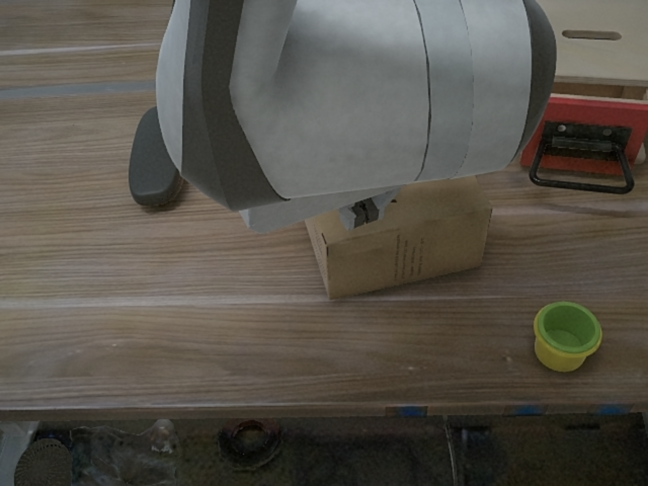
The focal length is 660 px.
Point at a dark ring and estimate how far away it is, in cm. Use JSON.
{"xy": [272, 436], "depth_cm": 143.5}
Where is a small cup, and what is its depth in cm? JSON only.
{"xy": [562, 327], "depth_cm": 59.1}
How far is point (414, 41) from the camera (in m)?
0.272
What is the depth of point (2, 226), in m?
0.734
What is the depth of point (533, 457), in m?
1.401
